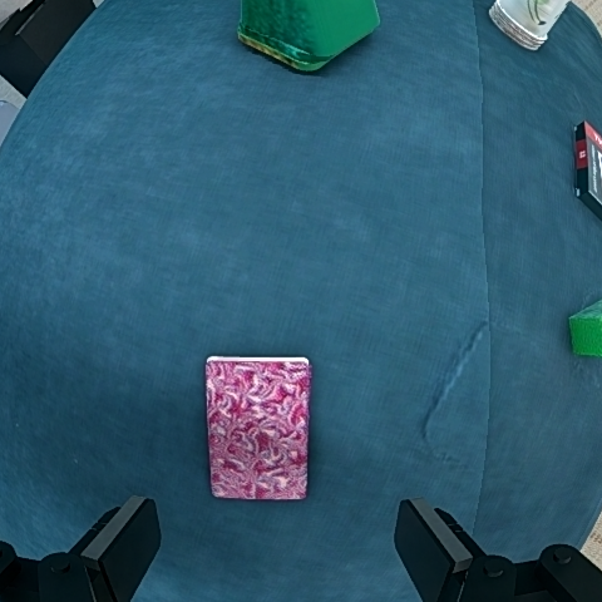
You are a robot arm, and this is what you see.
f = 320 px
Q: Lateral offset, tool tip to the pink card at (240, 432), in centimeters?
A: Probably 2.2 cm left.
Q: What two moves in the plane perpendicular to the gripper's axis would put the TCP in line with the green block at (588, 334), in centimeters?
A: Move the gripper 23.3 cm right and 5.4 cm up.
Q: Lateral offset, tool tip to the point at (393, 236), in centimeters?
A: Probably 6.9 cm right.
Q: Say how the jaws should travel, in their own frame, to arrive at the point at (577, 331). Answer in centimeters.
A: In the end effector's own frame, reaching the point at (577, 331) takes a move of 23.2 cm right, 5.6 cm up and 7.7 cm forward.
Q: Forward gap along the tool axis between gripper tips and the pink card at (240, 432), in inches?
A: Around 3.1 in to go.
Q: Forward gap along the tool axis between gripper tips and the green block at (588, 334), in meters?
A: Around 0.065 m forward.
